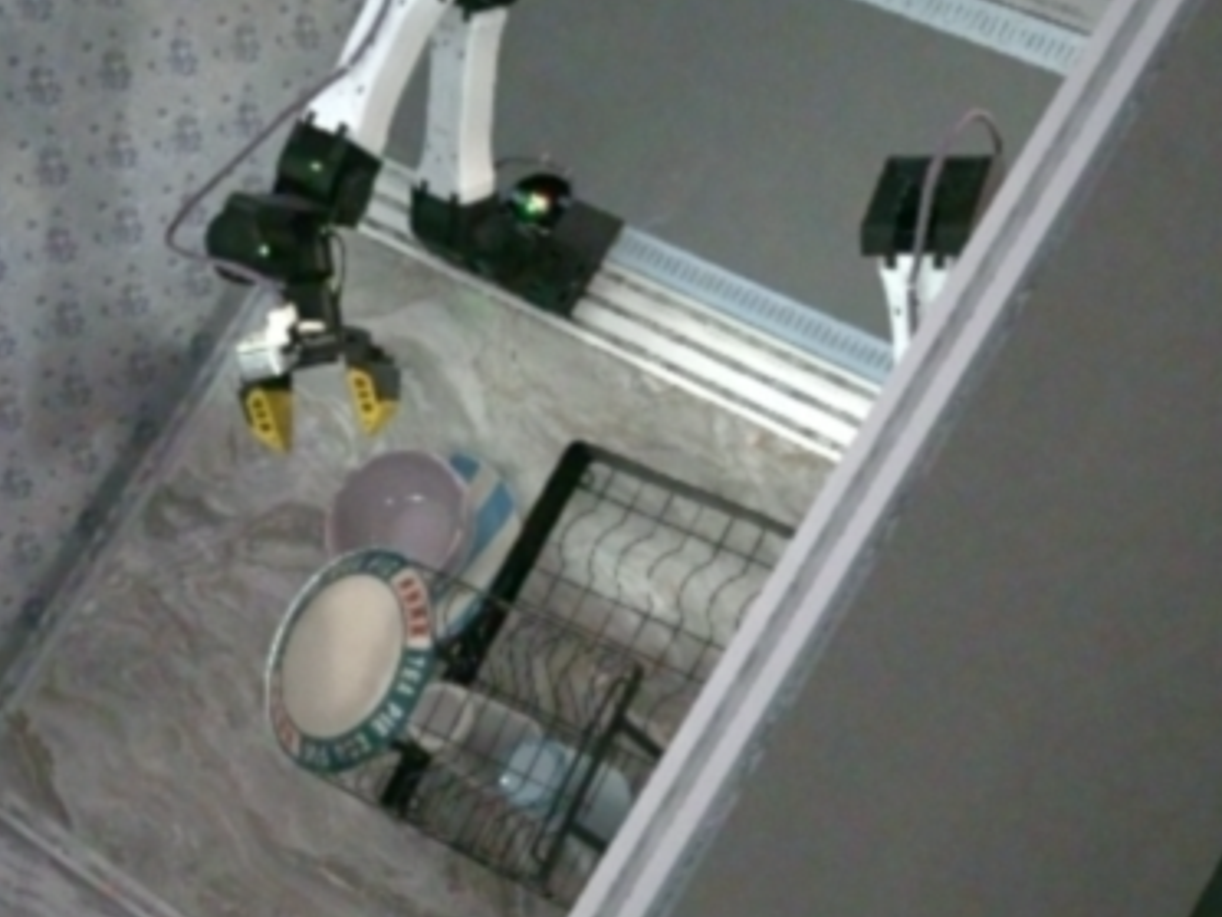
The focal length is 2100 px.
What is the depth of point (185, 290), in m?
2.303
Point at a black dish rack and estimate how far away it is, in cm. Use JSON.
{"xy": [563, 484], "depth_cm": 206.3}
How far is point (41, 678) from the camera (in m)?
2.247
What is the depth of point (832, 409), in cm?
206.0
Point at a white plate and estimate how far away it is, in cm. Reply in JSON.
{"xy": [372, 678], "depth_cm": 183.8}
